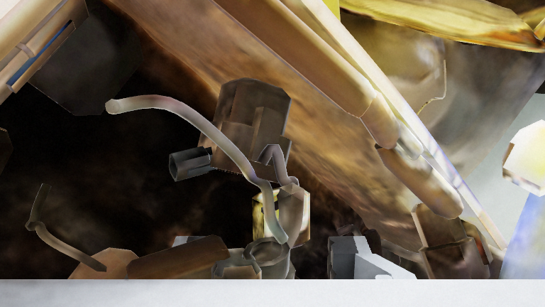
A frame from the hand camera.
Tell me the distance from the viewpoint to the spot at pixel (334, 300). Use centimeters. About 13.7 cm.
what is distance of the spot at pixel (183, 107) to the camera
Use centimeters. About 14.2 cm.
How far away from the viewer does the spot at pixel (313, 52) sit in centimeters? About 13.7 cm.
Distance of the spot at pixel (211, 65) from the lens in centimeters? About 23.0 cm.
